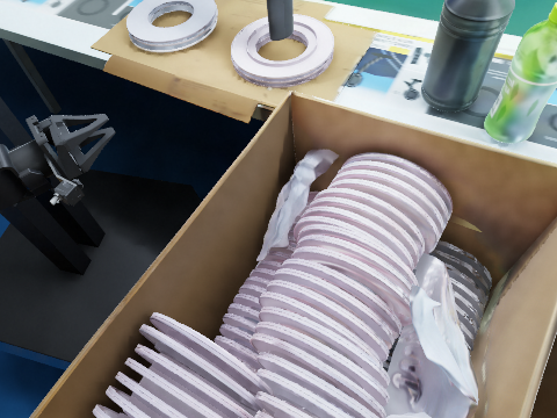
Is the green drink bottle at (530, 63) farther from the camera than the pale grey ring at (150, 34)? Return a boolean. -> False
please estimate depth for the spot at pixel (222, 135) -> 1828 mm.
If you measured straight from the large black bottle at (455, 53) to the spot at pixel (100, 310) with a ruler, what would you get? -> 1021 mm.
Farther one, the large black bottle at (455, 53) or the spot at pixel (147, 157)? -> The spot at pixel (147, 157).
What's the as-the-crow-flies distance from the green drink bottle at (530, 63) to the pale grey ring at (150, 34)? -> 679 mm.
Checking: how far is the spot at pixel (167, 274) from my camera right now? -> 586 mm.
